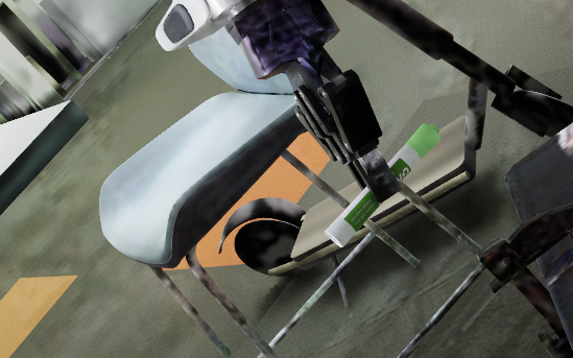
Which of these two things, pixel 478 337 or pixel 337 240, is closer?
pixel 337 240

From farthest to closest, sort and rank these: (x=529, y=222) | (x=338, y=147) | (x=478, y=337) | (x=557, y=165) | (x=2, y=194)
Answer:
(x=478, y=337) → (x=2, y=194) → (x=557, y=165) → (x=338, y=147) → (x=529, y=222)

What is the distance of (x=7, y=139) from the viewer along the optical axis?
5.378 feet

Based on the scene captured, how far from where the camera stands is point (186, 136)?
94.25 inches

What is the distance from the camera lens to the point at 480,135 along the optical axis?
2.684 meters

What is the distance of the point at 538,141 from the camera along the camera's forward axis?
277.2 cm

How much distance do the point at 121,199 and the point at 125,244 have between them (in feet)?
0.534

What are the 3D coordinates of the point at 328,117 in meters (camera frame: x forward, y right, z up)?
(0.901, 0.032, 0.047)

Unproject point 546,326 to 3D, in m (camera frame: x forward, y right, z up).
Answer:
(2.206, 0.483, -0.274)

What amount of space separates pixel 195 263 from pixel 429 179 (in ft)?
2.702

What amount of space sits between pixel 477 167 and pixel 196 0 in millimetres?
2052

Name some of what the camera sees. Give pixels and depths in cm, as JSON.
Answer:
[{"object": "chair", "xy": [185, 208], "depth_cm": 197.2}, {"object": "green marker", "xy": [361, 210], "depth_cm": 90.4}]

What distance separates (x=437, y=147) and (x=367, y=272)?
345 mm

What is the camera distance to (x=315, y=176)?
255.5 centimetres

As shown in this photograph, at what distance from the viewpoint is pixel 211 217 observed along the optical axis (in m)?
2.005

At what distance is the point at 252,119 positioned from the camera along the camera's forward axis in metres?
2.219

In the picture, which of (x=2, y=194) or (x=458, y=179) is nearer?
(x=2, y=194)

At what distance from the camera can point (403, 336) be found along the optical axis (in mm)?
2519
